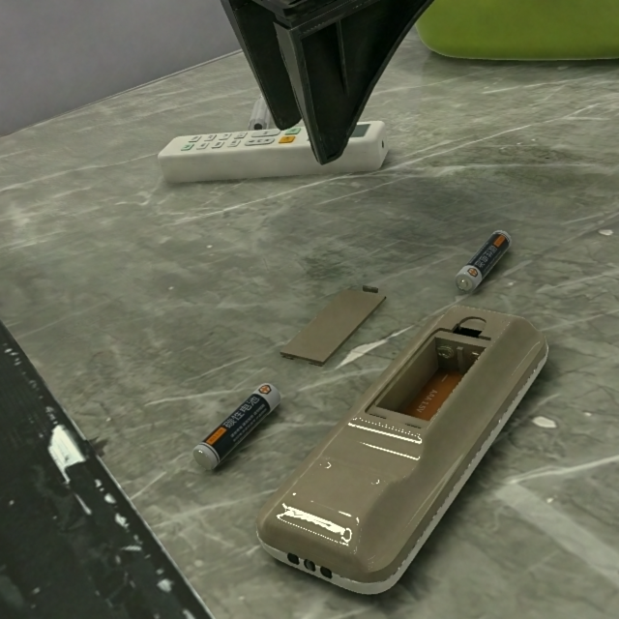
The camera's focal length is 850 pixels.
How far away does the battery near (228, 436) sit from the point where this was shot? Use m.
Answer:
~0.317 m
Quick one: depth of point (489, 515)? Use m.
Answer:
~0.272 m
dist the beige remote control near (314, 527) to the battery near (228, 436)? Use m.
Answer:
~0.073 m
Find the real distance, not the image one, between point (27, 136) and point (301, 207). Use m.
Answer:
~0.337 m
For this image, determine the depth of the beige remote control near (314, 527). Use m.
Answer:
~0.254 m
